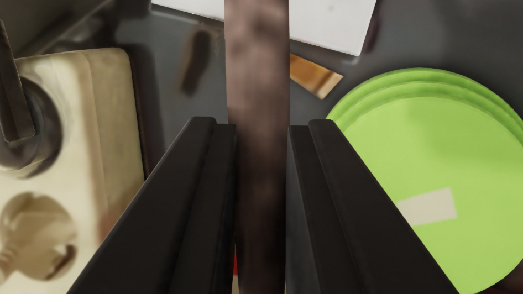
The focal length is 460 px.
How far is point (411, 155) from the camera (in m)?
0.153
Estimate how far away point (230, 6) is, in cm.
8.2
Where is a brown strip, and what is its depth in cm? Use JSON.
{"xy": [321, 82], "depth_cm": 18.4}
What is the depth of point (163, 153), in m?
0.206
